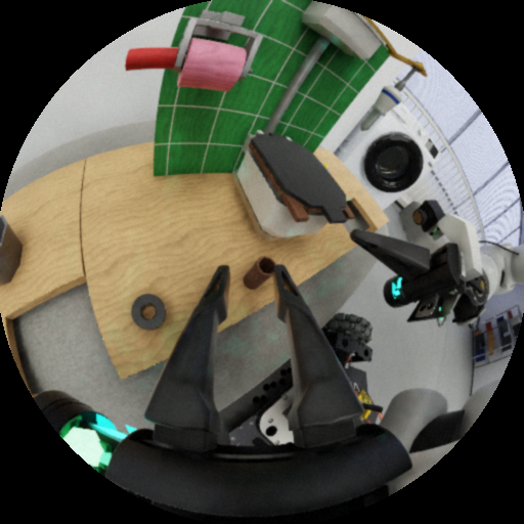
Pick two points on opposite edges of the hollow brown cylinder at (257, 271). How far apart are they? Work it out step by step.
True span ≈ 1.4 cm
Edge pixels: (252, 266), (266, 280)
Span in the image = √((266 − 252)² + (280 − 266)²) = 20 px
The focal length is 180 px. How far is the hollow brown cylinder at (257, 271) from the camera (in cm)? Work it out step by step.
Distance = focal length × true span ÷ span in the image = 180 × 1.4 ÷ 20 = 12.6 cm
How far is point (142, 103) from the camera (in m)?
0.29
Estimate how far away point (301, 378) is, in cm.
4.8
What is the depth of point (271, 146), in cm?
13.1
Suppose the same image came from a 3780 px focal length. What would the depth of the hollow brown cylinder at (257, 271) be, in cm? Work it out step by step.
Distance = focal length × true span ÷ span in the image = 3780 × 1.4 ÷ 20 = 264.6 cm
